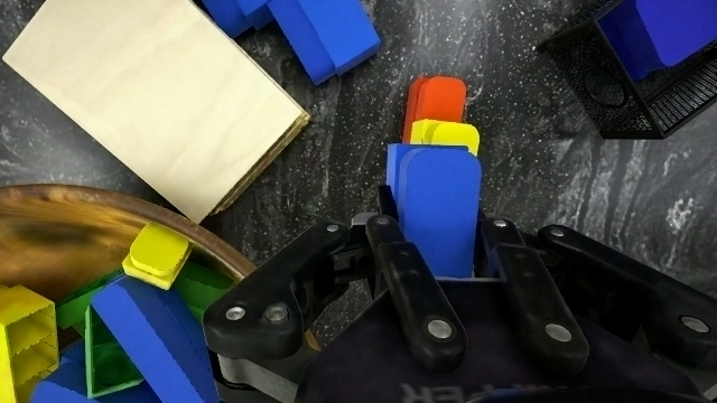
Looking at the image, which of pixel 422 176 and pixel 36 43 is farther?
pixel 36 43

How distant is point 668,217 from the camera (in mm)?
309

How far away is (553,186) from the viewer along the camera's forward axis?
0.301 metres

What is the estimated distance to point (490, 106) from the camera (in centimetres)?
28.6

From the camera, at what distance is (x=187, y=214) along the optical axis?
236 millimetres

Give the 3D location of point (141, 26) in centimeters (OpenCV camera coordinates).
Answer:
(-13.8, -11.2, 21.3)

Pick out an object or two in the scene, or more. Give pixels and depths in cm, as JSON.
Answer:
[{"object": "blue toy brick", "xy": [319, 26], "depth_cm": 24.1}, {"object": "small yellow toy brick", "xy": [154, 244], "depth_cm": 20.8}]

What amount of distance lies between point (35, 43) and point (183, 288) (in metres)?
0.193

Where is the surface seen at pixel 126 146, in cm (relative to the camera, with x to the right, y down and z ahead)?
(-15.8, -3.8, 22.6)

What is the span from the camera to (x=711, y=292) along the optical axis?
324 millimetres

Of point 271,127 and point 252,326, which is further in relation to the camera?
point 271,127

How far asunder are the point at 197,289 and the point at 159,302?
29 millimetres

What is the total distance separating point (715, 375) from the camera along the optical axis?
0.251 feet

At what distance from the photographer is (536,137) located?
11.49 inches

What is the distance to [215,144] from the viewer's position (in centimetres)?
22.8

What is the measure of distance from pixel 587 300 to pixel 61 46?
317 millimetres

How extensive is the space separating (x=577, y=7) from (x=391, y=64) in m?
0.158

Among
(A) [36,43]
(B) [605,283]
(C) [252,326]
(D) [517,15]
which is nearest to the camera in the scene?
(C) [252,326]
